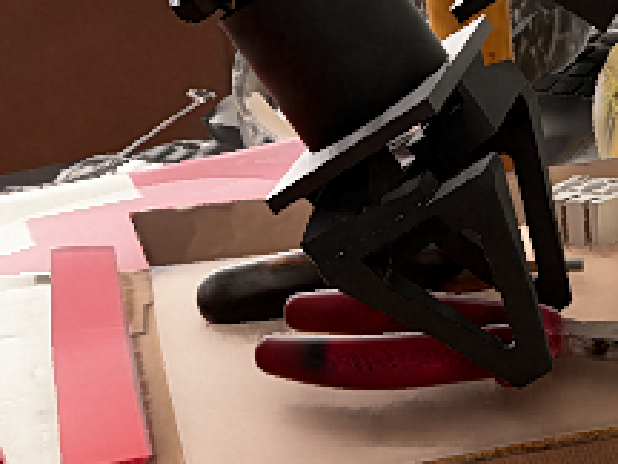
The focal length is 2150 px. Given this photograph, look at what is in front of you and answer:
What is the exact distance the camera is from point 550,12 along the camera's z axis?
1.263m

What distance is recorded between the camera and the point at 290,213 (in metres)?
0.932

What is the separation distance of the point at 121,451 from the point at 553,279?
16.5cm

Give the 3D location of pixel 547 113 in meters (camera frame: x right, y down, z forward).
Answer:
(0.144, -0.072, 1.300)

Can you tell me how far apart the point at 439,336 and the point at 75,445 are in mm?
132

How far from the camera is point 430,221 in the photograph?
68.6 cm

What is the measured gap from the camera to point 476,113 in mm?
701

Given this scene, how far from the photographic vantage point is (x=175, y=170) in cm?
105.4

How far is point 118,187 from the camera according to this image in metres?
1.040

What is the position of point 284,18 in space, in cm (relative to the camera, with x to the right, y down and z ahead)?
(-0.8, -6.8, 69.3)

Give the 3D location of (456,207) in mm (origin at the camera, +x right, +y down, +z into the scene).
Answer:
(46, -8, 673)

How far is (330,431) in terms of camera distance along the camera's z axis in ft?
2.379

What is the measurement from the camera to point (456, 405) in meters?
0.728

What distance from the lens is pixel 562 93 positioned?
4.309ft
